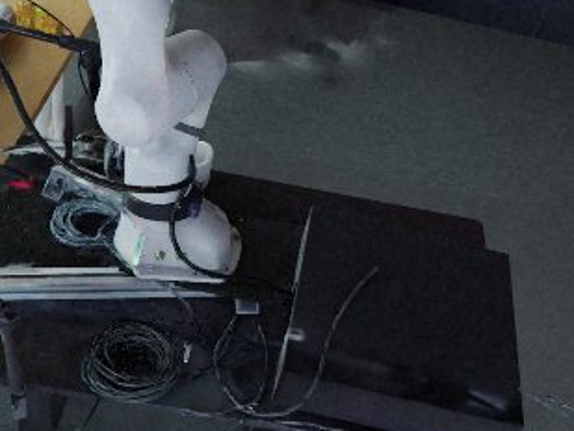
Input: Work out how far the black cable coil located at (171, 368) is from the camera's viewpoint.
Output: That's 1.3 m.
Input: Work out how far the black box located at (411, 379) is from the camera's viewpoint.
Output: That's 1.3 m.
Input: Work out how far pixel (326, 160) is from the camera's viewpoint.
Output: That's 3.1 m.
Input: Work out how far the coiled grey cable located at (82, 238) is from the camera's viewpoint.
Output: That's 1.5 m.
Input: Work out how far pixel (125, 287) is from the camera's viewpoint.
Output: That's 1.4 m.
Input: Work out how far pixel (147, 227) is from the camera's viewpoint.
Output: That's 1.4 m.
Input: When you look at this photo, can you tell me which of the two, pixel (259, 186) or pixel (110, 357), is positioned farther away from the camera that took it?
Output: Pixel (259, 186), by depth.
